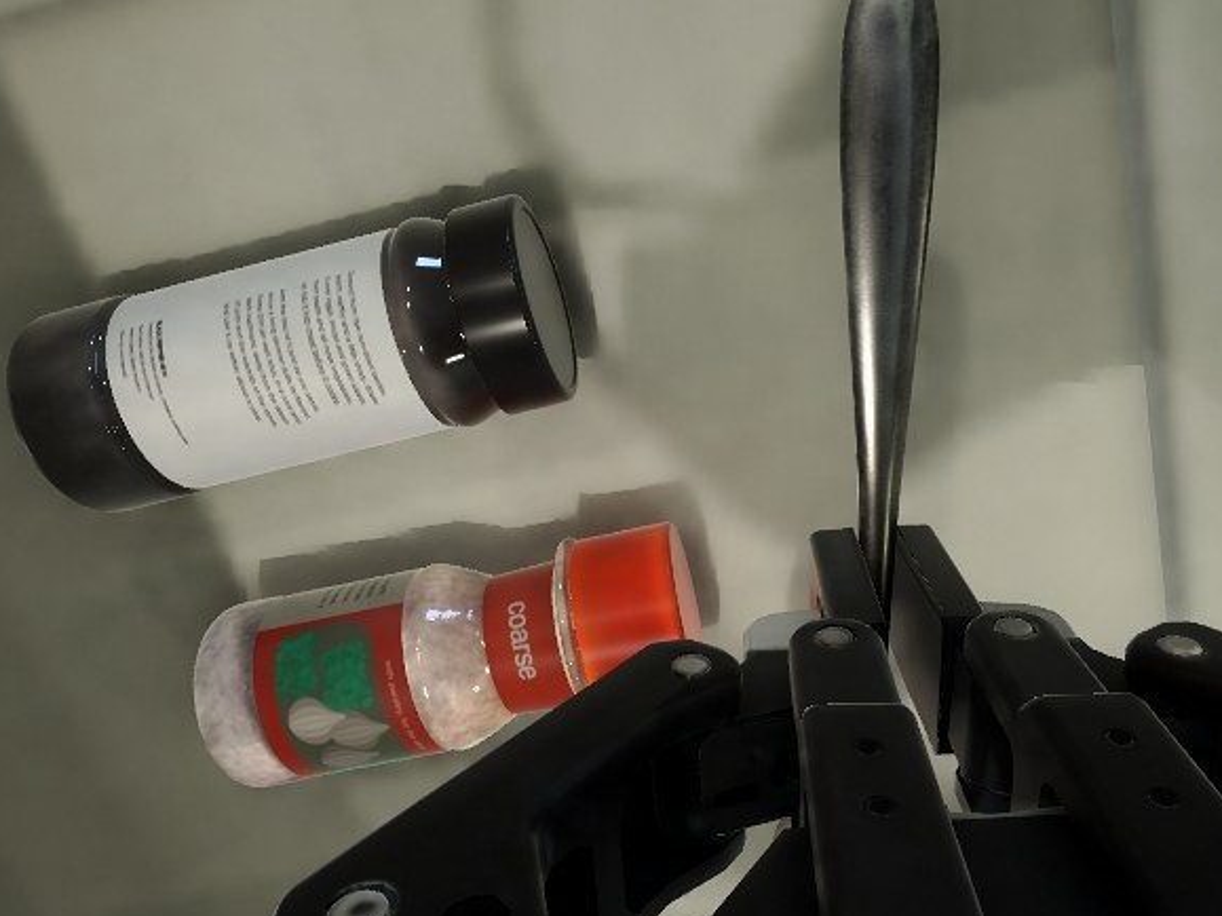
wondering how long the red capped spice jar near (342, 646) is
3.5in
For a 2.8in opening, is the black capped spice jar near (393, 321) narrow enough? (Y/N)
Y
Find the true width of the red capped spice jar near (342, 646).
1.7in
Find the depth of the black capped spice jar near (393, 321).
7.3in
